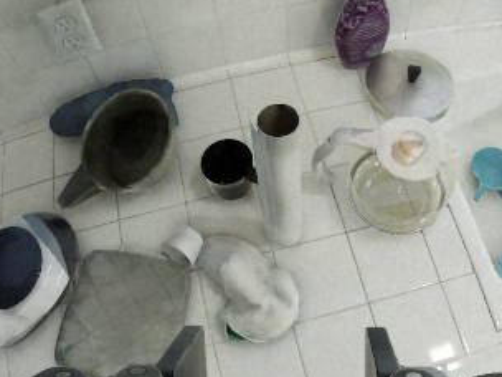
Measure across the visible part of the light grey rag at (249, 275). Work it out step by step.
Real size ~ 15.8 cm
Edge pixels: (237, 236), (269, 340)
Apparent size = sqrt((269 - 237)**2 + (340 - 236)**2) = 109 px
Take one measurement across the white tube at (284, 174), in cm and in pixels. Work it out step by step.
Real size ~ 4.7 cm
Edge pixels: (257, 174), (300, 174)
Apparent size = 300 - 257 = 43 px
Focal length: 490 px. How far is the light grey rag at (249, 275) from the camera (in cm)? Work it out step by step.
Depth = focal length * real size / apparent size = 490 * 15.8 / 109 = 71.0 cm
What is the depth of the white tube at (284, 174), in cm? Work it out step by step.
Depth = focal length * real size / apparent size = 490 * 4.7 / 43 = 53.6 cm
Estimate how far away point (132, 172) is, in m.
0.751
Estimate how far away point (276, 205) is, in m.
0.595
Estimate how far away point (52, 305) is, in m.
0.648
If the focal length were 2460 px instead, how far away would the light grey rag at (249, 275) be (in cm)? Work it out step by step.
Depth = focal length * real size / apparent size = 2460 * 15.8 / 109 = 356.6 cm
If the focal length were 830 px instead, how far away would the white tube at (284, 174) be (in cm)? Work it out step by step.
Depth = focal length * real size / apparent size = 830 * 4.7 / 43 = 90.7 cm
